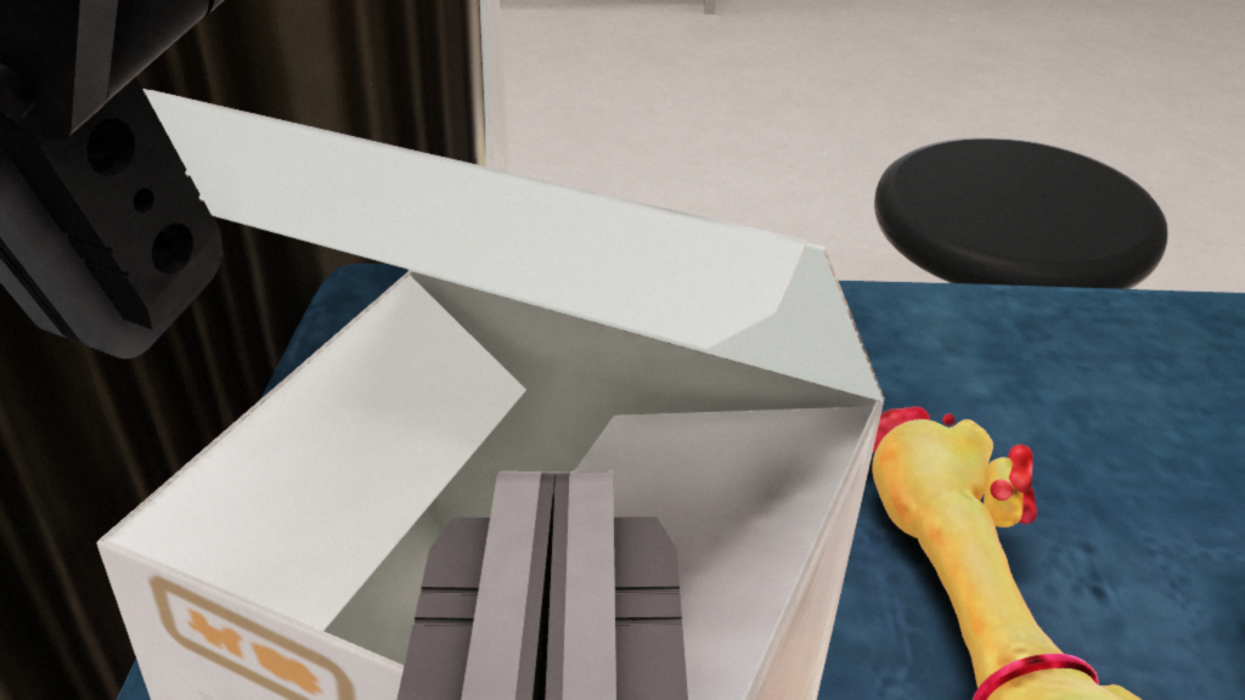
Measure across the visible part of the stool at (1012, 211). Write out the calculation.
Real span ≈ 32.3 cm
Edge pixels: (874, 207), (1164, 216)
Span in pixels = √((1164 − 874)² + (216 − 207)²) = 290 px
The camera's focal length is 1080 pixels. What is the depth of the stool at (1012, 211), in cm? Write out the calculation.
Distance = focal length × real span / span in pixels = 1080 × 32.3 / 290 = 120.3 cm
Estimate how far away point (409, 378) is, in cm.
20.1
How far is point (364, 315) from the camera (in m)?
0.216
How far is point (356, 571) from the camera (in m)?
0.164
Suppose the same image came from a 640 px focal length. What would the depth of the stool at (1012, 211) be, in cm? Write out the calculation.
Distance = focal length × real span / span in pixels = 640 × 32.3 / 290 = 71.3 cm
